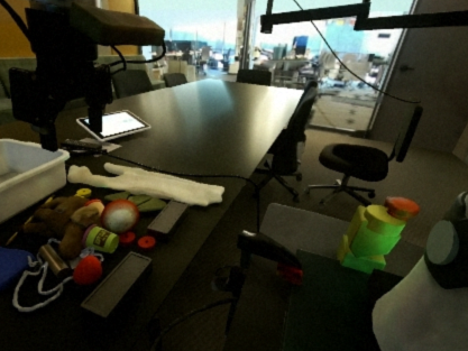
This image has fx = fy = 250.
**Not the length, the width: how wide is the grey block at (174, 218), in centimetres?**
5.8

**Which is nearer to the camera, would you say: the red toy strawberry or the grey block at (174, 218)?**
red toy strawberry

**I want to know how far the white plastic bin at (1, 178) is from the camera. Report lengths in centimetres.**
75.2

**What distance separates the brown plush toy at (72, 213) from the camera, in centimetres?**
53.2

